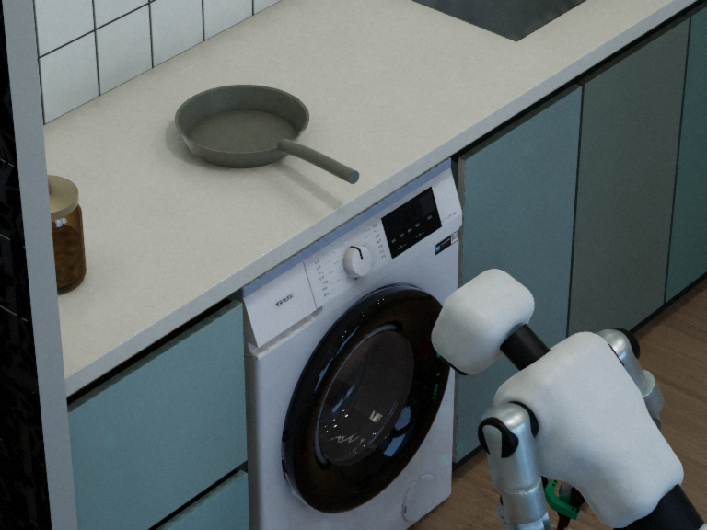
distance between the washing machine knob located at (362, 258) and the pan located at (214, 138): 1.2 feet
farther one between the cabinet door located at (611, 183) and the washing machine drawer located at (280, 300): the cabinet door
Euclidean the washing machine drawer located at (280, 300)–point (454, 362): 1.1 feet
sensor-to-pan located at (214, 138) distance: 14.5 feet
Euclidean distance the cabinet door located at (611, 183) to the washing machine filter cover located at (414, 510): 2.7 feet
